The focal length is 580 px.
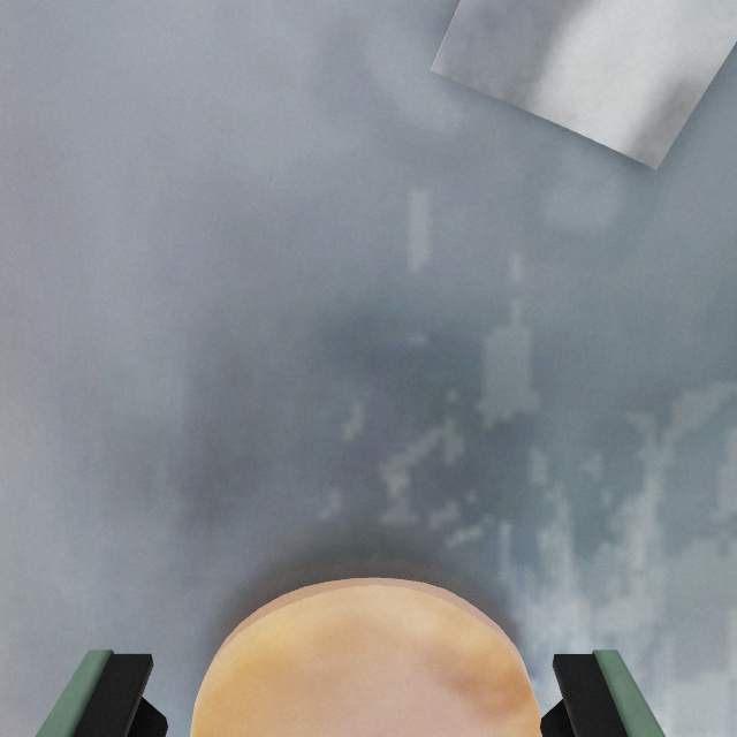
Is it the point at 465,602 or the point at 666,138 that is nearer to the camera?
the point at 666,138

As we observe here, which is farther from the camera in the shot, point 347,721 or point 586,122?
point 347,721

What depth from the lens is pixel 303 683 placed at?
12.5 cm

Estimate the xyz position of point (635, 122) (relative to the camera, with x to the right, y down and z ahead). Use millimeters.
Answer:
(42, -39, 90)

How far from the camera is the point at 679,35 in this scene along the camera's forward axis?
3.33 inches

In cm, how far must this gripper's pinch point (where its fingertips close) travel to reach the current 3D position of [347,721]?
2.3

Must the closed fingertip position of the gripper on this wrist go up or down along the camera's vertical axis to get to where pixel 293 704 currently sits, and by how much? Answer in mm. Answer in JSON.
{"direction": "down", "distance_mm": 18}

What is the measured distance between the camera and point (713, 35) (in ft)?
0.28

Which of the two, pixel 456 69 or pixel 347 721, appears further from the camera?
pixel 347 721

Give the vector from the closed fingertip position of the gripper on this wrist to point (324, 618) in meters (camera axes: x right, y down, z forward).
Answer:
(-0.006, -0.004, -0.002)

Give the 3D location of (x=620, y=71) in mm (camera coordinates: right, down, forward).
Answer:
(38, -45, 87)

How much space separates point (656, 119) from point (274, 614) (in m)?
0.12

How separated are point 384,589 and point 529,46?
0.10 metres

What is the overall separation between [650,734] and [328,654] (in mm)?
61

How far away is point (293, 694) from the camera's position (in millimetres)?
127

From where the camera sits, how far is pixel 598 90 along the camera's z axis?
89 millimetres

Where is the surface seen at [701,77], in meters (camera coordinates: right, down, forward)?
(0.050, -0.044, 0.087)

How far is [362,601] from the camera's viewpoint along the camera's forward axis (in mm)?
121

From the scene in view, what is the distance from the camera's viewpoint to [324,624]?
4.76 inches

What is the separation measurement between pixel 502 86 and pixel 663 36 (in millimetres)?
24

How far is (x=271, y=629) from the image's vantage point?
4.89 inches

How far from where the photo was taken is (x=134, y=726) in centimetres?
10.7

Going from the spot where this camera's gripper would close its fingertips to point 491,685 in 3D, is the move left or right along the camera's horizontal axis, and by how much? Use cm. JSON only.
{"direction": "right", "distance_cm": 3.0}

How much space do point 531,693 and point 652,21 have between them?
13.4cm
